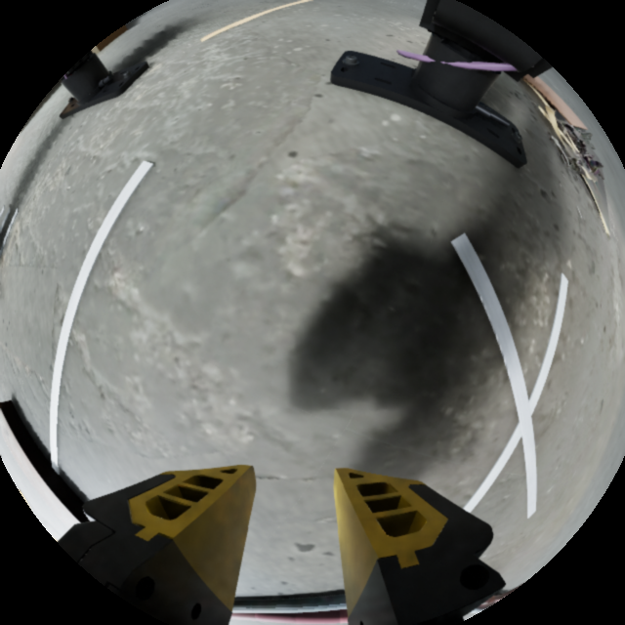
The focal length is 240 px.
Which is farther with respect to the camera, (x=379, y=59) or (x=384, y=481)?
(x=379, y=59)

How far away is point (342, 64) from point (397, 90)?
5.7 centimetres

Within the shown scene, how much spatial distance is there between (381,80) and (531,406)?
0.30m

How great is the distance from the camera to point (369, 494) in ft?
0.21

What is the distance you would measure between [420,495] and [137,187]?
0.757ft

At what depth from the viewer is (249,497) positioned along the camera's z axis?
73 mm

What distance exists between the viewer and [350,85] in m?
0.13

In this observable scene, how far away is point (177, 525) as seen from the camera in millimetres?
30

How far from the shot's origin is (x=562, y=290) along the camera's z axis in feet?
0.42

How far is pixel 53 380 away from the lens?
0.11 m

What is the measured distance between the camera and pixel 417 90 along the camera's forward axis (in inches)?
4.75

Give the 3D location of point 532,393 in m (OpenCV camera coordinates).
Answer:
(0.178, 0.065, 0.125)

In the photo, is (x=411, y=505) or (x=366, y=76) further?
(x=366, y=76)

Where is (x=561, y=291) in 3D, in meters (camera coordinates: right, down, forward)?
(0.226, -0.019, 0.130)

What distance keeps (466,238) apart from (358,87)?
0.15 meters

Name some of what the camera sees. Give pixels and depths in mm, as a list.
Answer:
- straight strip (476, 273): 123 mm

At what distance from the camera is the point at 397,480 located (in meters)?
0.06
